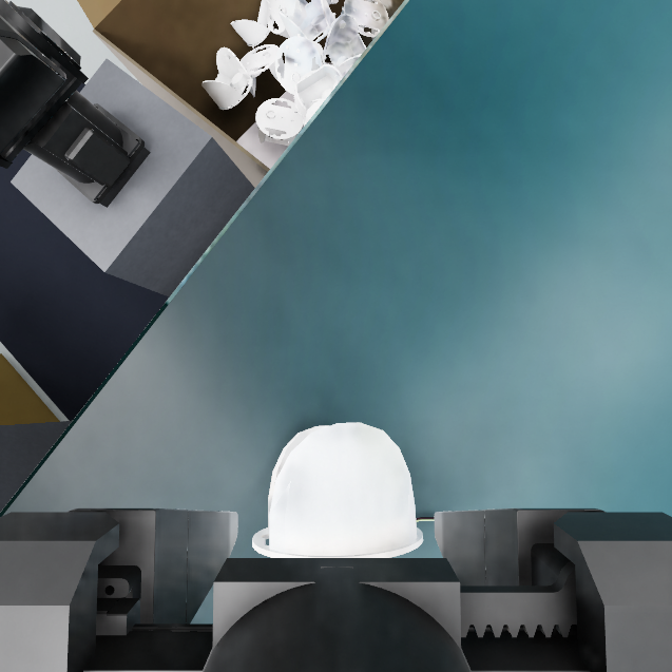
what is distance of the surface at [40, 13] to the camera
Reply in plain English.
I'd estimate 143.8 cm.
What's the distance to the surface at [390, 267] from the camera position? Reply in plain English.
Estimated at 29.1 cm.
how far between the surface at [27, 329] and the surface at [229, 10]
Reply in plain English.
It comes to 104.6 cm.
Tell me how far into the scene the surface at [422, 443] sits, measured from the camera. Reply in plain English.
It's roughly 27.0 cm from the lens.
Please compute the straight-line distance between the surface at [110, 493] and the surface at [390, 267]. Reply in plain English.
Somewhere around 26.3 cm.
